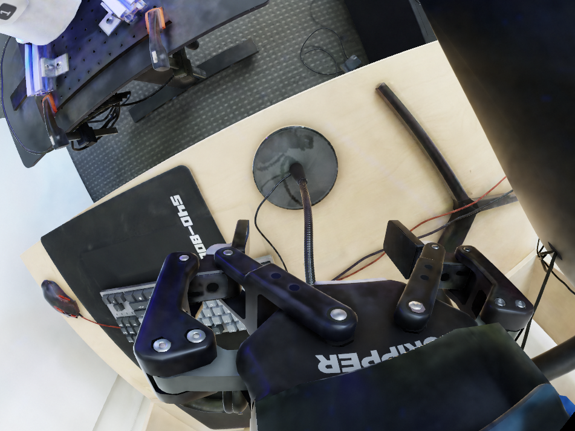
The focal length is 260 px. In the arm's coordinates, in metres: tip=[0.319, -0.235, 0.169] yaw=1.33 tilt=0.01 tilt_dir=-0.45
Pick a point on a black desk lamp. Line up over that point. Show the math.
Black desk lamp: at (314, 147)
Going straight down, the gripper lands at: (290, 164)
Gap right in the image: about 0.031 m
Gap up in the image: about 0.025 m
Image right, in the arm's axes = (cos(yaw), sin(yaw)) = (cos(1.33), sin(1.33)) = (0.238, 0.971)
Image up, in the arm's axes = (-sin(yaw), cos(yaw)) = (-0.971, 0.238)
Move = gap right * image right + gap up * image up = 0.031 * (0.238, 0.971) + 0.025 * (-0.971, 0.238) = (-0.017, 0.036) m
Target = tip + move = (0.319, -0.235) + (-0.017, 0.036) = (0.302, -0.199) m
Length of the move = sqrt((-0.017)^2 + 0.036^2) = 0.040 m
Already lined up (within 0.02 m)? 0.040 >= 0.02, so no
